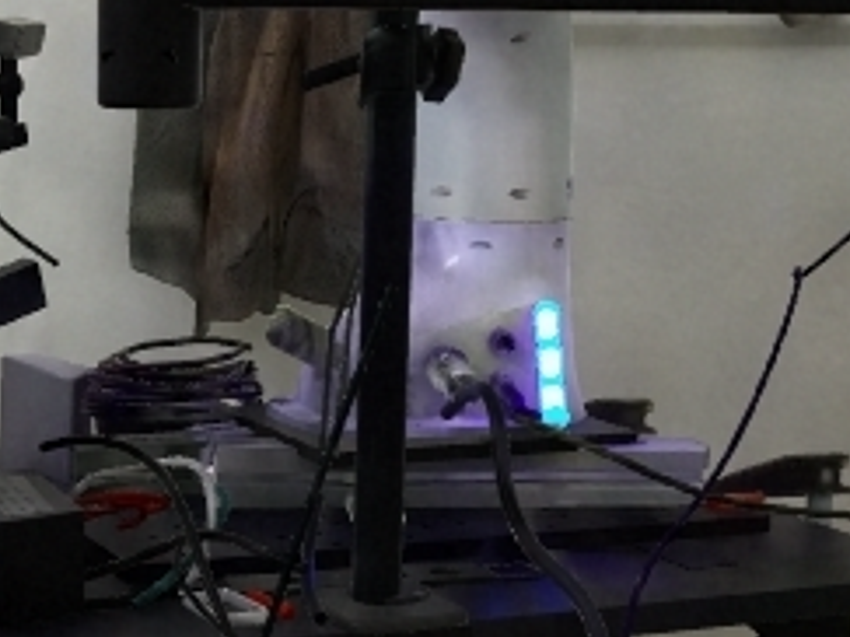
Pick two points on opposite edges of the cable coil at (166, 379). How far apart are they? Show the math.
Real size ≈ 11.3 cm
Endpoints: (91, 379), (254, 379)
Size in the image = 254 - 91 = 163 px
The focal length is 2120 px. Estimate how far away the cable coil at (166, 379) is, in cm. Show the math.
Depth = focal length · real size / size in the image = 2120 · 11.3 / 163 = 147.0 cm
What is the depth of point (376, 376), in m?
1.164
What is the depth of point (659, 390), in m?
2.231
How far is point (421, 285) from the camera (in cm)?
142.9
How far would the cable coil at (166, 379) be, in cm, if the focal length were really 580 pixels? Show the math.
Depth = focal length · real size / size in the image = 580 · 11.3 / 163 = 40.2 cm
